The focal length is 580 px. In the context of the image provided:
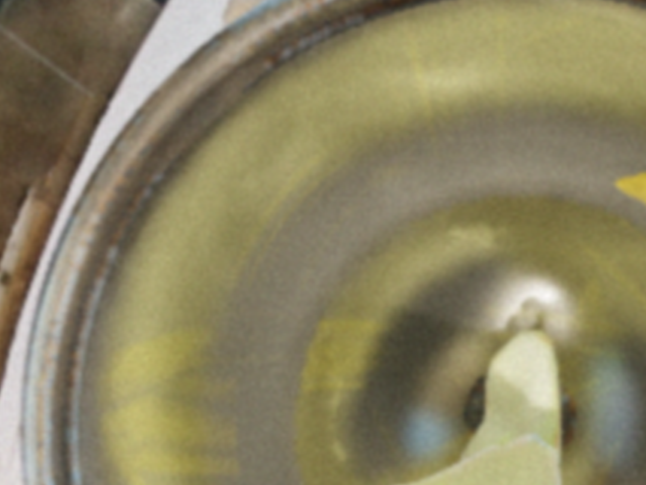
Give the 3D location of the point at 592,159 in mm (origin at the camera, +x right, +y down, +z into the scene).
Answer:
(147, -48, 291)

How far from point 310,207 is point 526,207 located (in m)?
0.158

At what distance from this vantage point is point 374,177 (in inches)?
12.21

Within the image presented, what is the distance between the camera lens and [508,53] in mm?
220

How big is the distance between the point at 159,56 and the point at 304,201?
0.422m

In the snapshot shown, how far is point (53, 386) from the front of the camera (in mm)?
194

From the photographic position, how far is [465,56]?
22.4 cm

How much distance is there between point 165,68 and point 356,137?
1.378 feet

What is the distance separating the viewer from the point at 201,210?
0.778ft

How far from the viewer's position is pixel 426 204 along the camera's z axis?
0.367 m

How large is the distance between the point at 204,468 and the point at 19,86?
45.0 centimetres

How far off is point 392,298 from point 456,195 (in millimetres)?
92

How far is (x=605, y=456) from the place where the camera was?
0.364 meters

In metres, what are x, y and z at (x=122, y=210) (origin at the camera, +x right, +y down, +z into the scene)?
(-0.074, -0.012, 0.205)

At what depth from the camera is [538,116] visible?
0.266m

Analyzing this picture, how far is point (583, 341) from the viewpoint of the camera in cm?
39.0

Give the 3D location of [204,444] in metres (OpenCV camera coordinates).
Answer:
(-0.061, 0.099, 0.273)
